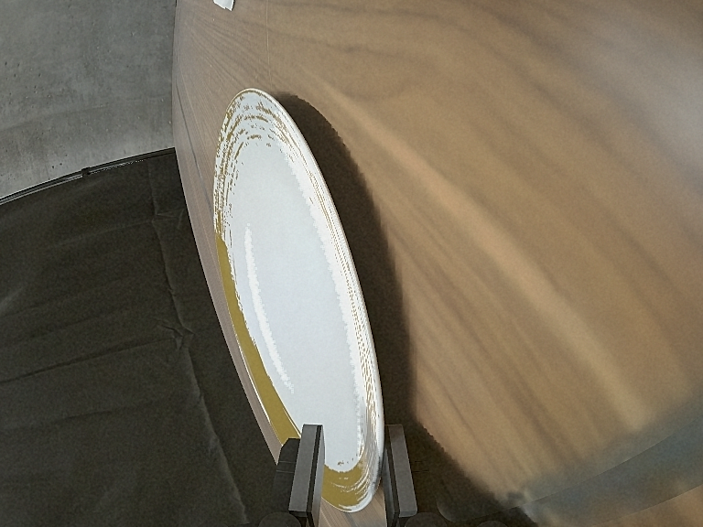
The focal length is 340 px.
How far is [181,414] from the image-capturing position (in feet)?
1.547

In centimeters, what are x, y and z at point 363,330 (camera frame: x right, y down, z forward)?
(0.4, 2.0, 9.8)

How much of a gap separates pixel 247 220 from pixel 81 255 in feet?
2.267

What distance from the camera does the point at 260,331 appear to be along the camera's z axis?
0.288 m

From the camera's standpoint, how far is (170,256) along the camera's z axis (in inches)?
27.90

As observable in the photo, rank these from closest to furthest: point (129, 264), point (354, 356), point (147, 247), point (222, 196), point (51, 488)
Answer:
point (354, 356), point (222, 196), point (51, 488), point (129, 264), point (147, 247)

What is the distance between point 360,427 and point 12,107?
1367 mm

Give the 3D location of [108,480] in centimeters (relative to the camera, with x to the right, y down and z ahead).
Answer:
(-35.9, 32.1, 34.5)

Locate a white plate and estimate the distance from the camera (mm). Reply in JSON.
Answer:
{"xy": [279, 251], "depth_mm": 196}

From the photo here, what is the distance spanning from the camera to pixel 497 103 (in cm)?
6.4

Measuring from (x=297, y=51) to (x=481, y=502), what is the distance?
19.5 cm

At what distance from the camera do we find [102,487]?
13.08 inches

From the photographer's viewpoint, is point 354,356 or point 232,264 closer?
point 354,356

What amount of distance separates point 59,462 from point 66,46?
1118 mm

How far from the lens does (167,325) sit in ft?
1.913

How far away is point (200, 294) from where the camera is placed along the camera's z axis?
0.662 metres

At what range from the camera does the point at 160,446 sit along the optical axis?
16.68 inches

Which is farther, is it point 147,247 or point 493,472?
point 147,247
